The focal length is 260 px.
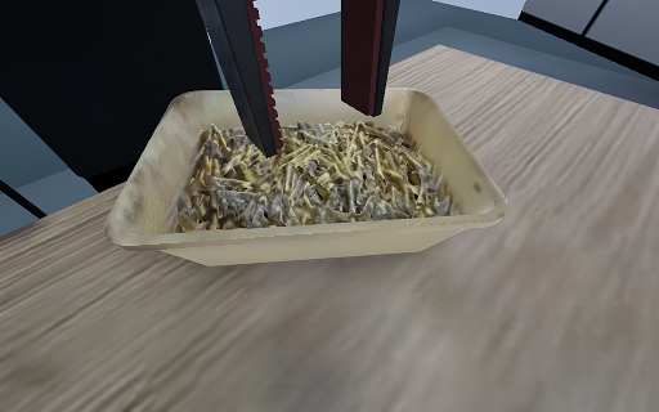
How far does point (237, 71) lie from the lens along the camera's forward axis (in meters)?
0.076

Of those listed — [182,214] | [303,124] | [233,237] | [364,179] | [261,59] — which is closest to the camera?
[261,59]

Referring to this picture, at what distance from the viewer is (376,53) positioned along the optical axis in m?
0.099

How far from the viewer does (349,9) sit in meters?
0.099

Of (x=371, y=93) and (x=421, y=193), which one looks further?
(x=421, y=193)

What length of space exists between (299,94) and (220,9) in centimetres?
12.1

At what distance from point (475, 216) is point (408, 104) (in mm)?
111

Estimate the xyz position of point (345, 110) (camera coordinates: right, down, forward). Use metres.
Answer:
(0.012, -0.070, 0.190)

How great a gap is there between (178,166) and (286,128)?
7.6cm

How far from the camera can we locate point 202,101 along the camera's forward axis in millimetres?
180

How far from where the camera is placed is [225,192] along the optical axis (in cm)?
14.4

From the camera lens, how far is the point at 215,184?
0.149 metres

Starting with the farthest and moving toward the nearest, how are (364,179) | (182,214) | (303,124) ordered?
(303,124), (364,179), (182,214)

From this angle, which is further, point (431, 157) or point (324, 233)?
point (431, 157)

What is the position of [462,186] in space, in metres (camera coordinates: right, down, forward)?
(0.072, -0.011, 0.139)

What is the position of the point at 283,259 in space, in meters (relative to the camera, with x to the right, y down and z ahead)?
(-0.026, 0.031, 0.149)

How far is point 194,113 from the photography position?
18.1 centimetres

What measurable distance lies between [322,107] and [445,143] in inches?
3.48

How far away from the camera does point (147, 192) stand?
5.02 inches

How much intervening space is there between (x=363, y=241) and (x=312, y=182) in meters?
0.047

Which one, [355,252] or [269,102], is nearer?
[269,102]

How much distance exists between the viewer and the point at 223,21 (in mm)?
66

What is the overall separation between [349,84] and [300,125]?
0.076 m
